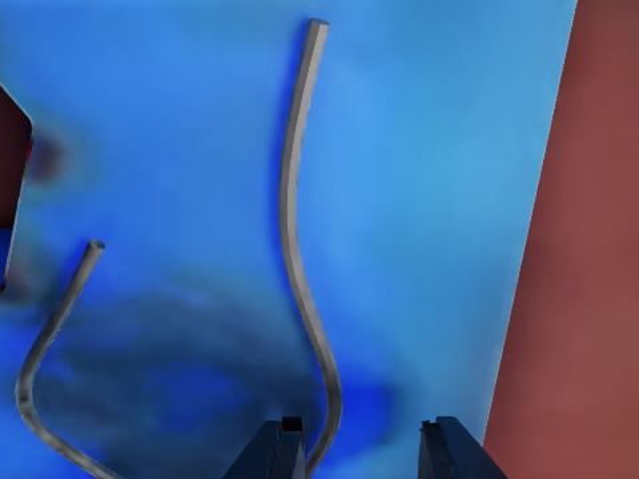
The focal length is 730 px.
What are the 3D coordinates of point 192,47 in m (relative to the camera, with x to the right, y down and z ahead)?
(-0.014, -0.021, 0.079)

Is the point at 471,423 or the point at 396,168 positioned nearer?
the point at 396,168

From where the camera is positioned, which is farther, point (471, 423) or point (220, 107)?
point (471, 423)

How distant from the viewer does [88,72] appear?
0.265ft

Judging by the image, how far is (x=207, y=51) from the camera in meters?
0.08

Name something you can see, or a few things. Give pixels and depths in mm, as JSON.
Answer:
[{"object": "thin curved metal rod", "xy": [320, 338], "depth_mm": 96}]

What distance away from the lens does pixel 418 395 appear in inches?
4.10

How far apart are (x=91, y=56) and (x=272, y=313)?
3.9cm

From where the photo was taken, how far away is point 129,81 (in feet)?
0.27

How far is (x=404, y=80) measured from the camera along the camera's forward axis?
8.1cm

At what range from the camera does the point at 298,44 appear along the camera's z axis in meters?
0.08

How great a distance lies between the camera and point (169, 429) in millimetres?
107

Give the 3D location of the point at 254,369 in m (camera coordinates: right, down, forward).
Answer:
(-0.009, 0.018, 0.102)

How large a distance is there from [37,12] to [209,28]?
18 millimetres

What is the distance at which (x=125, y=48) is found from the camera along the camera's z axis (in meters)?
0.08

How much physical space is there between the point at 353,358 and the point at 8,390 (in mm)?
49

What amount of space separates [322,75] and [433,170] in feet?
0.06
